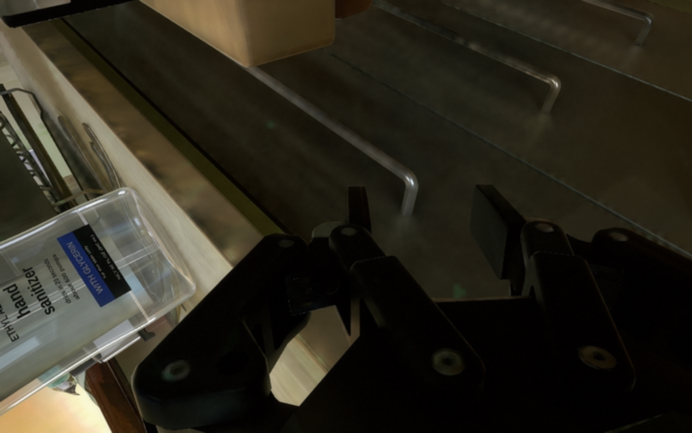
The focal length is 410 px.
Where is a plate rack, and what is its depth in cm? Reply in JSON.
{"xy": [28, 201], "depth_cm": 46.6}
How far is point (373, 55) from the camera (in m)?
0.443
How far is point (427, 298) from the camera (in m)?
0.085
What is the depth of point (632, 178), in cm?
32.4
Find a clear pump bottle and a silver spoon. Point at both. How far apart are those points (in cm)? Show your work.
Clear pump bottle: pixel (82, 277), depth: about 26.7 cm
Silver spoon: pixel (117, 183), depth: about 35.0 cm
Difference in the image plane: about 7.2 cm
Depth difference = 35.0 - 26.7 = 8.3 cm
Straight-line distance = sqrt(difference in the image plane^2 + depth difference^2) = sqrt(7.2^2 + 8.3^2) = 11.0 cm
